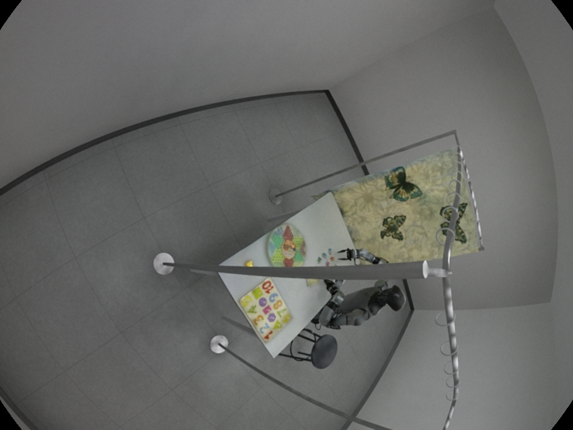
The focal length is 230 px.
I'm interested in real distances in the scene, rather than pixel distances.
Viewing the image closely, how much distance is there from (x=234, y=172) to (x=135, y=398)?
2.085m

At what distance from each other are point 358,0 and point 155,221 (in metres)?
2.123

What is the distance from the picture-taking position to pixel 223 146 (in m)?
2.011

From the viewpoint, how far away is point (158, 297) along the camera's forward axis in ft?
4.739

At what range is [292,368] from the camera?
2.042 metres

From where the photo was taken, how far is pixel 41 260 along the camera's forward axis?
92.7 centimetres

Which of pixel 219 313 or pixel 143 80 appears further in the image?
pixel 219 313

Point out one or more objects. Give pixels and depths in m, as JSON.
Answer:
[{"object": "stool", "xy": [323, 355], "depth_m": 1.718}, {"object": "number puzzle board", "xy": [268, 315], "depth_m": 1.136}]

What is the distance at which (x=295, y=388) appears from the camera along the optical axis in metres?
2.007

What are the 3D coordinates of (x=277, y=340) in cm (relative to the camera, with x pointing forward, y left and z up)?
(115.9, 5.0, -68.3)

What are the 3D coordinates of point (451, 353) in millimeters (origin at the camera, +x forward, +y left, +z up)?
(392, -393, -328)

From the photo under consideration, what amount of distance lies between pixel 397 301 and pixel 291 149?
1.971 metres

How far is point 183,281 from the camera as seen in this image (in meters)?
1.592

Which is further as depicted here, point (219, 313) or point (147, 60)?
point (219, 313)

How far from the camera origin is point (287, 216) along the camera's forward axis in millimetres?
1961

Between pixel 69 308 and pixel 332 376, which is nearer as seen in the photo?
pixel 69 308

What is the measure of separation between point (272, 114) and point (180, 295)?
2.050m

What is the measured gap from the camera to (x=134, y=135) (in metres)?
1.496
